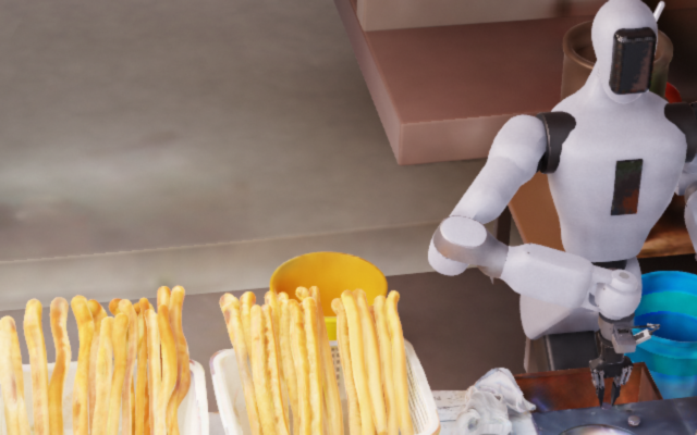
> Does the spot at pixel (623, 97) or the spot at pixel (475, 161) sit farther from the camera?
The more distant is the spot at pixel (475, 161).
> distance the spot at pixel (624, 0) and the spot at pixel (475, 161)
Looks like 6.6 feet.
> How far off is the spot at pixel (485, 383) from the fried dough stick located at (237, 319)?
Somewhere around 1.8 feet.
